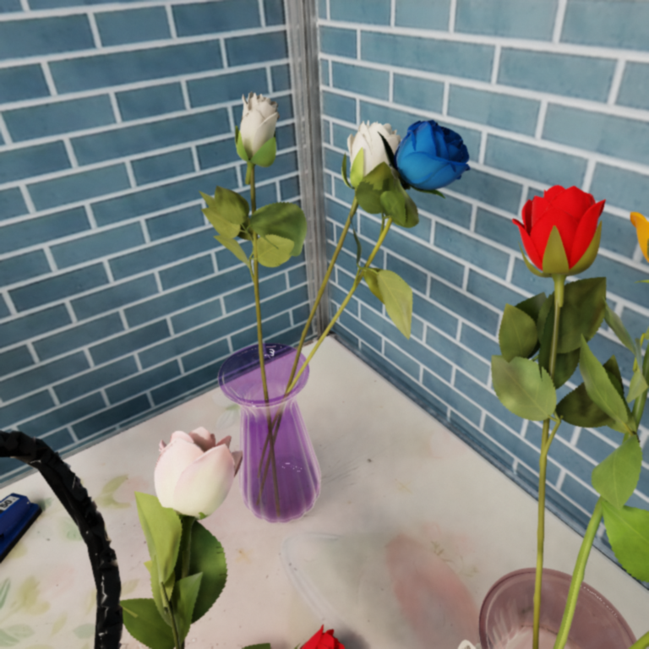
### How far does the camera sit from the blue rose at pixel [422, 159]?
About 37.4 cm.

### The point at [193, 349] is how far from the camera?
About 86.8 cm.

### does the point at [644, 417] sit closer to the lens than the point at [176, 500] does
No.

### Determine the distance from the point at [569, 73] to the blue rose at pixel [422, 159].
About 19.0 cm.

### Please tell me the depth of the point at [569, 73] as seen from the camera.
About 45.2 cm.

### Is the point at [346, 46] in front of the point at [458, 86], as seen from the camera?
No.

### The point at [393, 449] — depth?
About 73.4 cm.

